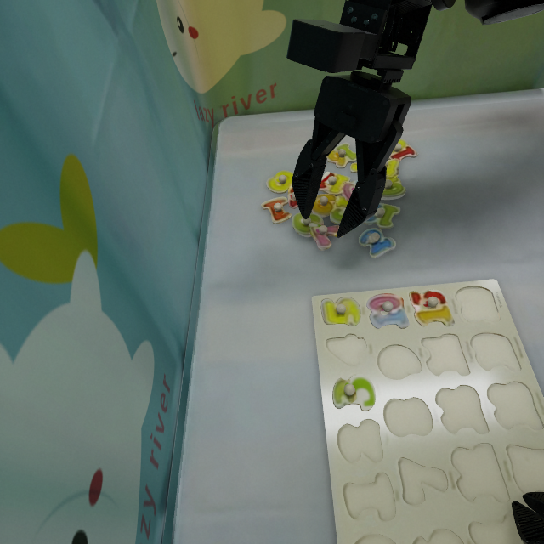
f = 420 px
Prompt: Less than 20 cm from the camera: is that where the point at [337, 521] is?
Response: No.

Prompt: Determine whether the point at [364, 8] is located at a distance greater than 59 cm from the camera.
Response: No.

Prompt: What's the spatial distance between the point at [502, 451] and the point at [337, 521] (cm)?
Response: Looks like 16.9 cm.

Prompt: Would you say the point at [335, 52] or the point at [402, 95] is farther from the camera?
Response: The point at [402, 95] sits farther back.

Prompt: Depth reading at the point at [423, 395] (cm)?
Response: Looks like 43.1 cm.

